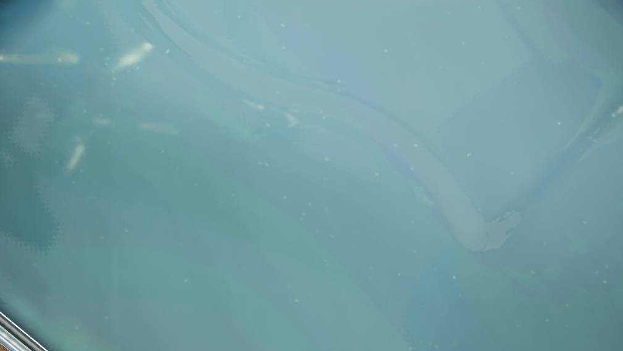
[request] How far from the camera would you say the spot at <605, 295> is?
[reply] roughly 0.54 meters
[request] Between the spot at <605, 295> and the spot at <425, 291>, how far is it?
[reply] roughly 0.04 meters
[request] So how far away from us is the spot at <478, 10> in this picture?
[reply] roughly 0.57 meters
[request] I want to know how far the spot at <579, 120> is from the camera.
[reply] roughly 0.56 meters
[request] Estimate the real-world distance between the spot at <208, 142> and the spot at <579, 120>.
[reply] roughly 0.09 meters
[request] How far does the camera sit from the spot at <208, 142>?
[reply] roughly 0.56 meters
